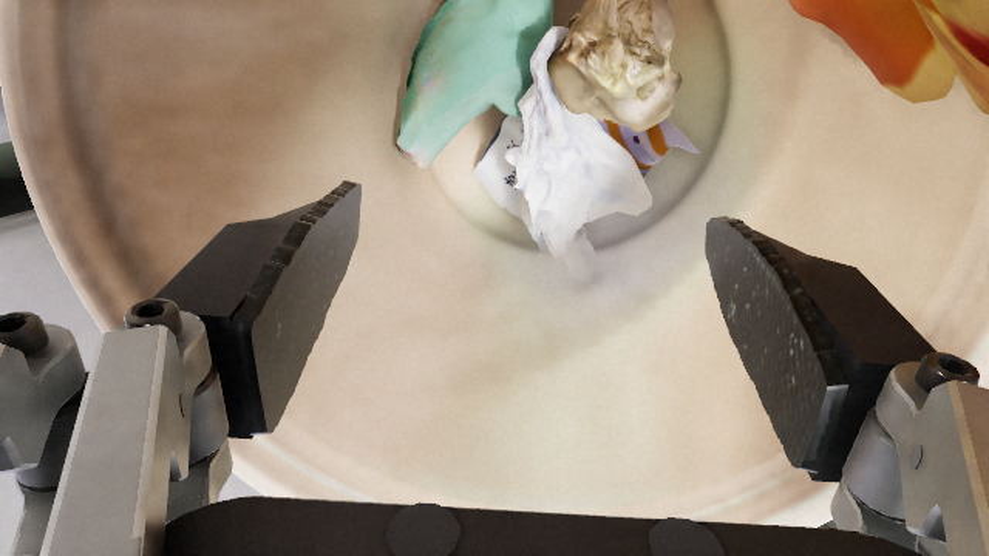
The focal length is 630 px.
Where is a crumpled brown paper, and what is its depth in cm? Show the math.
Position in the image: (604, 73)
Edges: (547, 65), (670, 65)
Size in the image = 670 - 547 = 123 px
Actual size ~ 5.7 cm
Distance from the camera = focal length * actual size / size in the image = 630 * 5.7 / 123 = 29.2 cm
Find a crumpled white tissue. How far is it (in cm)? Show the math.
Position in the image: (578, 159)
Edges: (514, 184), (610, 136)
Size in the image = sqrt((610 - 514)**2 + (184 - 136)**2) = 107 px
Actual size ~ 5.8 cm
Distance from the camera = focal length * actual size / size in the image = 630 * 5.8 / 107 = 34.1 cm
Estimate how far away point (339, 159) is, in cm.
32.5
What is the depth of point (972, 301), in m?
0.156
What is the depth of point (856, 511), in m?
0.076
